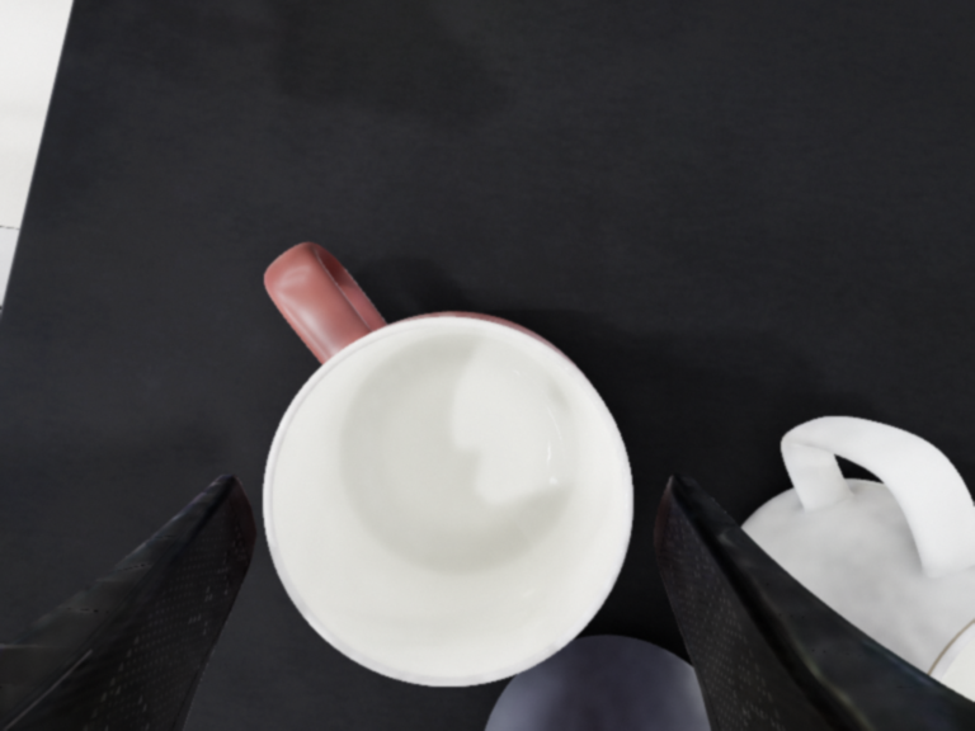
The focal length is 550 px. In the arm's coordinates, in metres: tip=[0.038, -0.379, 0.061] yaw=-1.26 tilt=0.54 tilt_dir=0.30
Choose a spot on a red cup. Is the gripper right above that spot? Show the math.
Red cup: at (470, 442)
Spot straight below the gripper: (464, 459)
Gap right in the picture ≈ 0.002 m
Gap up in the picture ≈ 0.007 m
Picture right, in the arm's axes = (cos(yaw), sin(yaw)) = (cos(-1.26), sin(-1.26)) = (0.306, -0.952)
Picture up, in the arm's axes = (-sin(yaw), cos(yaw)) = (0.952, 0.306)
Move = gap right · picture right + gap up · picture up = 0.002 · (0.306, -0.952) + 0.007 · (0.952, 0.306) = (0.007, 0.000) m
Goal = tip + move = (0.038, -0.379) + (0.007, 0.000) = (0.045, -0.379) m
Distance to move = √(0.007² + 0.000²) = 0.007 m
Lined up (within 0.02 m)? 0.007 < 0.02, so yes
